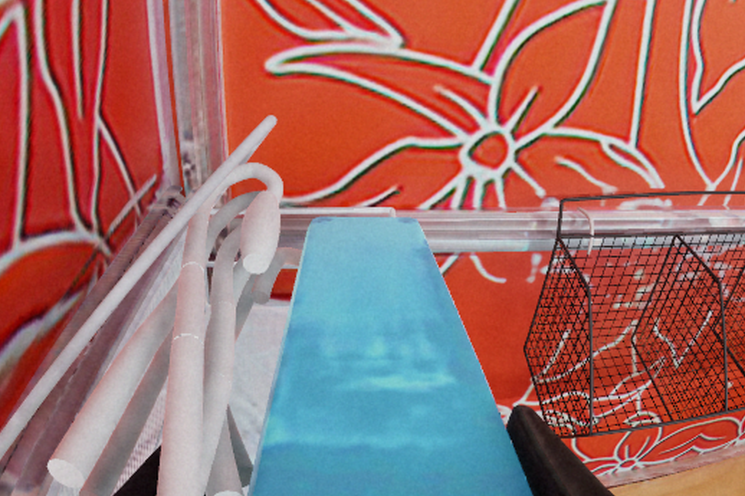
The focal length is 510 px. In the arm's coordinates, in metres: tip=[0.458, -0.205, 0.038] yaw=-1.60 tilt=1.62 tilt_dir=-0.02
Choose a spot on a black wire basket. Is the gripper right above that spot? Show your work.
Black wire basket: at (689, 233)
Where the gripper would land: (352, 487)
Error right in the image ≈ 0.288 m
Error up in the image ≈ 0.251 m
Image right, in the arm's axes = (cos(yaw), sin(yaw)) = (cos(-1.60), sin(-1.60)) = (-0.029, -1.000)
Image up, in the arm's axes = (-sin(yaw), cos(yaw)) = (1.000, -0.029)
Move = error right × image right + error up × image up = 0.288 × (-0.029, -1.000) + 0.251 × (1.000, -0.029) = (0.243, -0.295) m
New position = tip + move = (0.458, -0.205) + (0.243, -0.295) = (0.701, -0.500) m
Distance to move = √(0.243² + (-0.295)²) = 0.382 m
Lined up (within 0.02 m)? 0.382 ≥ 0.02, so no
